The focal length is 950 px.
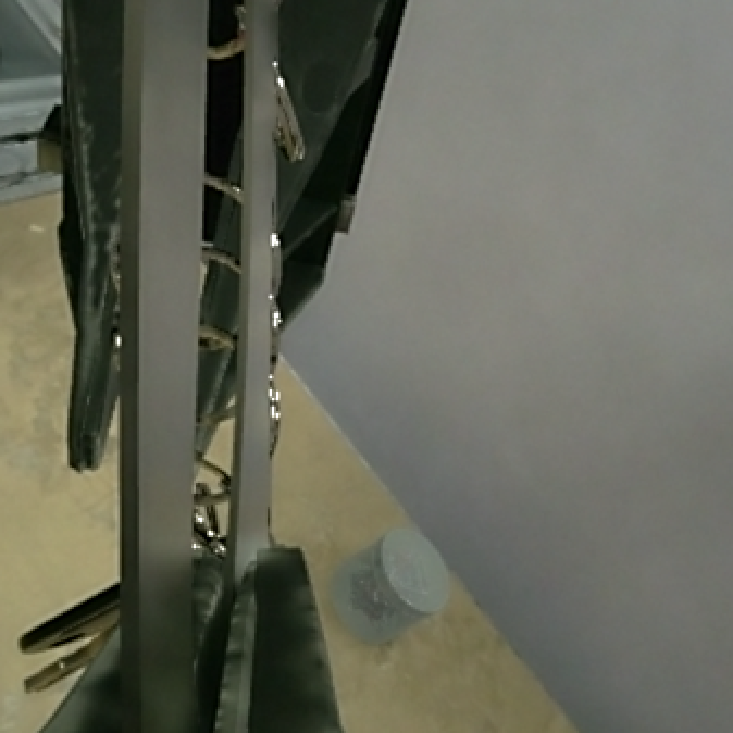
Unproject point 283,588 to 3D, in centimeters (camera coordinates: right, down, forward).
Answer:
(-0.7, 1.8, 7.7)

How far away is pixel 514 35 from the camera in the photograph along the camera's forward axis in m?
0.610

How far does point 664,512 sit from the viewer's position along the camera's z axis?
0.666 meters

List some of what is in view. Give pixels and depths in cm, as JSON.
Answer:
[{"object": "small round container", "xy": [375, 610], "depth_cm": 58.1}]

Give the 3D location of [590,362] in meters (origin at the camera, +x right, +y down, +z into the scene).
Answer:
(0.153, -0.003, 0.655)

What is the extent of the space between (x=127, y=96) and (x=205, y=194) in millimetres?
193

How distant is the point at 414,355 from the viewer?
713 mm

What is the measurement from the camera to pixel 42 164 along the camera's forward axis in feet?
0.769

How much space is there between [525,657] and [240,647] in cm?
73.0

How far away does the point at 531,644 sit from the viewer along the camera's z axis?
2.455ft

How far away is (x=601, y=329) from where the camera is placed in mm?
645

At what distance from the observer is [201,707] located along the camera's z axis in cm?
7.0

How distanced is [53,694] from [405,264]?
0.379 metres

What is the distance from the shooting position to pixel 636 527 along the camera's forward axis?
678 mm

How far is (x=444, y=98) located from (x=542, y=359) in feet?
0.627
